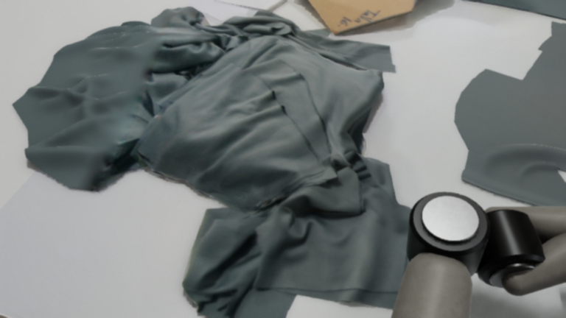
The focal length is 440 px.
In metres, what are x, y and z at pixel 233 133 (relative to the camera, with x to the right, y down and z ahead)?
(-0.060, -0.031, 0.537)

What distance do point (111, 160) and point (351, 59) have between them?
0.404 meters

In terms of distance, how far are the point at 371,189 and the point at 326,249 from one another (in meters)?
0.098

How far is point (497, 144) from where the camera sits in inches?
24.32

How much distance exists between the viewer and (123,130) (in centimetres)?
56.2

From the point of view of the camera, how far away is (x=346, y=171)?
20.68 inches

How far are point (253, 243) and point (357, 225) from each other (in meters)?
0.121

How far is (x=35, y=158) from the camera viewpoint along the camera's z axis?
0.533 metres

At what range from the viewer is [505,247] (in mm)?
372

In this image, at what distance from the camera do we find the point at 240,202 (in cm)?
51.7

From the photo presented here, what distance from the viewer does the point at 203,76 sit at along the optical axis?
0.611 m

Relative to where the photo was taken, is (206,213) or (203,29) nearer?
(206,213)

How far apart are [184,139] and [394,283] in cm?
29.6

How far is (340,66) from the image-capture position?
680 millimetres

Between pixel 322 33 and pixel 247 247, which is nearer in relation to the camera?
pixel 247 247

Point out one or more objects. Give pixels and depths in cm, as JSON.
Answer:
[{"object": "grey fabric offcut", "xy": [191, 18], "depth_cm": 75.8}]

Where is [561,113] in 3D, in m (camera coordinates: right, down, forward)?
(0.425, -0.069, 0.674)

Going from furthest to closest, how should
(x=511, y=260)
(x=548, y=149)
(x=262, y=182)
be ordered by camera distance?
(x=548, y=149) → (x=262, y=182) → (x=511, y=260)
